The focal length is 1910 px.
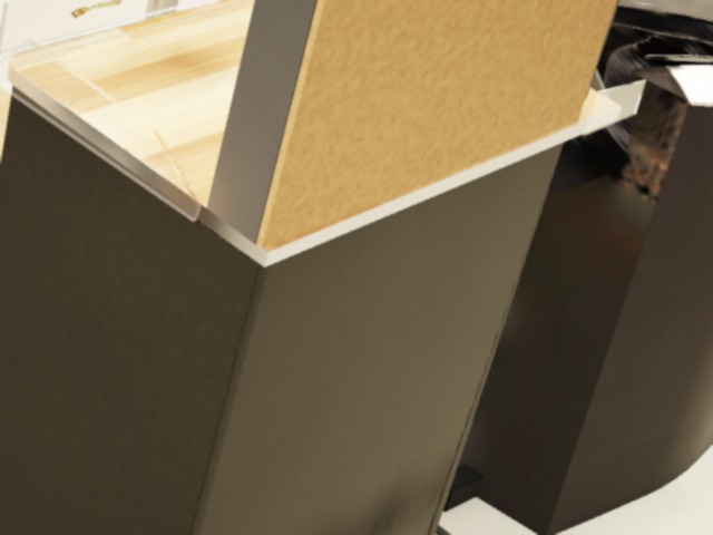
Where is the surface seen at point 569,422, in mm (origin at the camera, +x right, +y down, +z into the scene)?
(200, 146, 1793)

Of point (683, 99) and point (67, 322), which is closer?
point (67, 322)

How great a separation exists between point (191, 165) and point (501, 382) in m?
0.657

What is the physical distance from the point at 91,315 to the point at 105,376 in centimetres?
4.3

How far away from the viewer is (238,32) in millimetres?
1401

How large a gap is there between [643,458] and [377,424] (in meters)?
0.547

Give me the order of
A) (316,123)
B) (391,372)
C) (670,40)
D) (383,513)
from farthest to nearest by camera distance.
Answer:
1. (670,40)
2. (383,513)
3. (391,372)
4. (316,123)

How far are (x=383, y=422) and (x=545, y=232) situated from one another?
14.04 inches

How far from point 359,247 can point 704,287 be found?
0.621 m

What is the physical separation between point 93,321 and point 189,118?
154 mm

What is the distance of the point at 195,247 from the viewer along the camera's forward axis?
1215 mm

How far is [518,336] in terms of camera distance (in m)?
1.788

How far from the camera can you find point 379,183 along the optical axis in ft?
4.069

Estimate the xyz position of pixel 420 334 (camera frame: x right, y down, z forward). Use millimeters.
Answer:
(47, 50, 1408)

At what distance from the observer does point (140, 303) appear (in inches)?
49.89

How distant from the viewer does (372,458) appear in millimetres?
1462

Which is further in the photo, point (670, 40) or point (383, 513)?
point (670, 40)

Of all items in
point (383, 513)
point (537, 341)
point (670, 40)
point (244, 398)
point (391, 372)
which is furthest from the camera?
point (537, 341)

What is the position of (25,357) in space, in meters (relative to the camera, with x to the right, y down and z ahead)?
(-0.237, 0.064, 1.371)

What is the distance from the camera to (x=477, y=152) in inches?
51.92

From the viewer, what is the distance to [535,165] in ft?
4.590

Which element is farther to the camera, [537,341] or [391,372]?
[537,341]

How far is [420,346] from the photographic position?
55.82 inches
